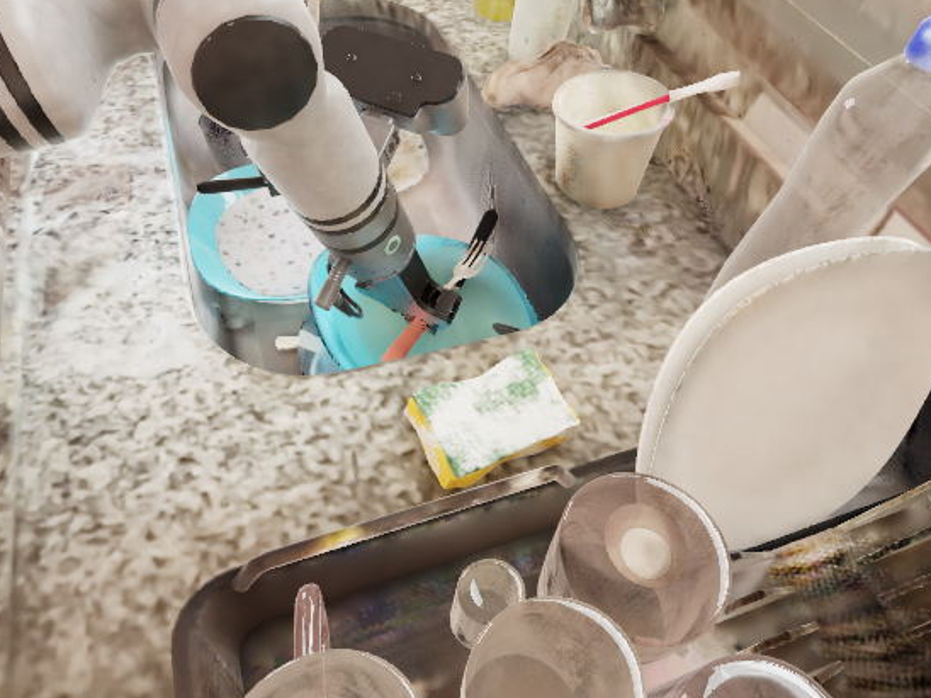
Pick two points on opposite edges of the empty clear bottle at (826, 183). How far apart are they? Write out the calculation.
Real size: about 5.8 cm
Opposite edges: (796, 159), (872, 220)
Size in pixels = sqrt((872 - 796)^2 + (220 - 159)^2) = 97 px
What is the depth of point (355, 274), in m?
0.398
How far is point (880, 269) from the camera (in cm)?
28.4
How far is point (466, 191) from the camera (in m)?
0.735
